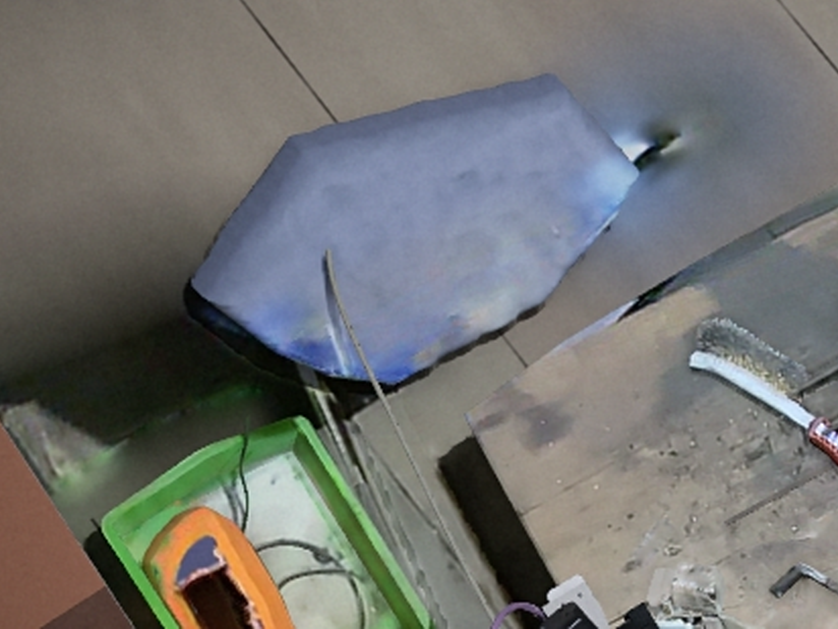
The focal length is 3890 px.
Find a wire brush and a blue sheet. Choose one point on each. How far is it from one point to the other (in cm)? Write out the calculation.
Wire brush: pixel (723, 351), depth ≈ 447.0 cm
Blue sheet: pixel (527, 196), depth ≈ 472.5 cm
Gap in the image plane ≈ 28.8 cm
Depth gap = 472.5 - 447.0 = 25.5 cm
Distance = √(gap in the image plane² + depth gap²) = √(28.8² + 25.5²) = 38.5 cm
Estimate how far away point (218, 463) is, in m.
4.688
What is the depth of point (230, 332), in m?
4.801
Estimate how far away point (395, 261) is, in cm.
469.7
